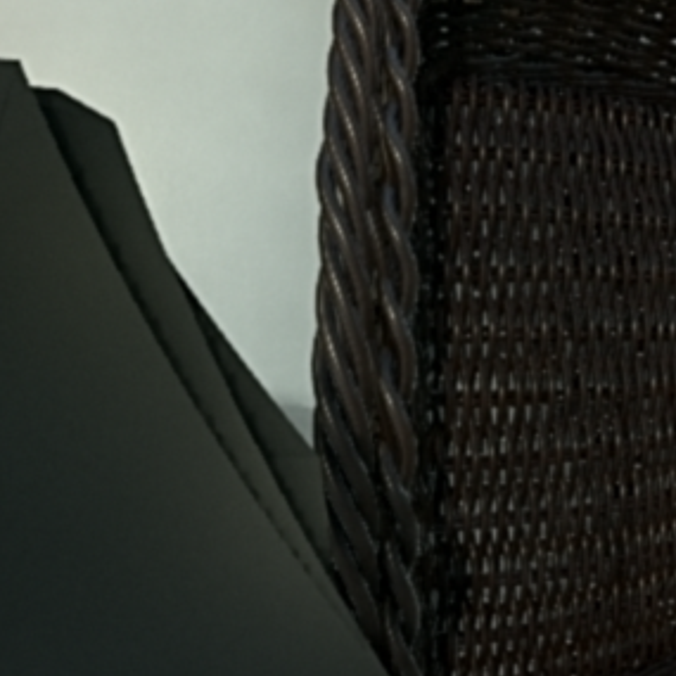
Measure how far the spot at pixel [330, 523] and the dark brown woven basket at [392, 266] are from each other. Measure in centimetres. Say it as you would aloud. five centimetres
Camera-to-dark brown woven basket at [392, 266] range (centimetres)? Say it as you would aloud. eleven centimetres
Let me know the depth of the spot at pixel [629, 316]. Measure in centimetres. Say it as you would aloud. twenty-one centimetres
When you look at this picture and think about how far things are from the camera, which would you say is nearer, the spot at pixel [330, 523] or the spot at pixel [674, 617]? the spot at pixel [330, 523]
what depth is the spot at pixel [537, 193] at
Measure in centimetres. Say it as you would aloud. twenty-one centimetres
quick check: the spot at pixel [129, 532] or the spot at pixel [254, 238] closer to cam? the spot at pixel [129, 532]
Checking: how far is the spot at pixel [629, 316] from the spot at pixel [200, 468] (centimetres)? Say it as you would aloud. twenty-one centimetres
